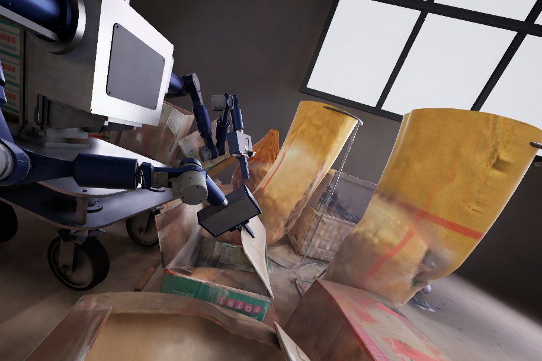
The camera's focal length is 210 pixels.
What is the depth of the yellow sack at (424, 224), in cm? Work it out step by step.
Physical span ≈ 57.0 cm
Edges: (387, 299), (482, 111)
Apparent span = √((482 - 387)² + (299 - 111)²) = 211 px
Distance from the camera = focal length · physical span / apparent span = 210 · 57.0 / 211 = 56.7 cm
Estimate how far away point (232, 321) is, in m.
0.432
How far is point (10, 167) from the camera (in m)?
0.292
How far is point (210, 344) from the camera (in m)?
0.439
